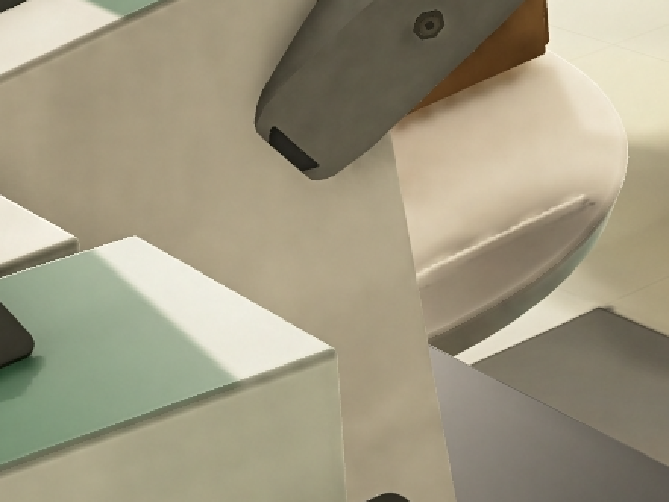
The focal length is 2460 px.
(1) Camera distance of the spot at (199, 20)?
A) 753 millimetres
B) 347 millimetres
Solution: B
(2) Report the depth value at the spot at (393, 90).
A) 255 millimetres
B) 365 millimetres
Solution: B
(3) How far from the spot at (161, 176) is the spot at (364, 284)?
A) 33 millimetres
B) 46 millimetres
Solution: B
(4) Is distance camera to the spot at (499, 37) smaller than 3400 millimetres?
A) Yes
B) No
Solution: A
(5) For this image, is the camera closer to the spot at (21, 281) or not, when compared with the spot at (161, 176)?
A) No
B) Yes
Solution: B
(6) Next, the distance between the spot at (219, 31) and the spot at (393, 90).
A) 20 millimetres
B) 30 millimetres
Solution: B
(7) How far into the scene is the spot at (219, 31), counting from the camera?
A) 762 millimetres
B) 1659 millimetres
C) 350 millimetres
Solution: C
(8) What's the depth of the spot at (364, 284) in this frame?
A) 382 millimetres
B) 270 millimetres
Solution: A
